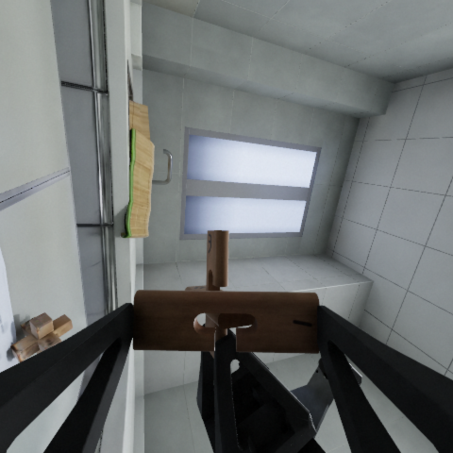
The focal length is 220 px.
Along the approach axis only, how far from the fingertips to the wooden burr puzzle in centimeters? No need to be exact.
14
How much should the hand move in the plane normal to the approach direction to point right at the wooden burr puzzle in centimeters? No need to be exact. Positive means right and down.
-25, 19
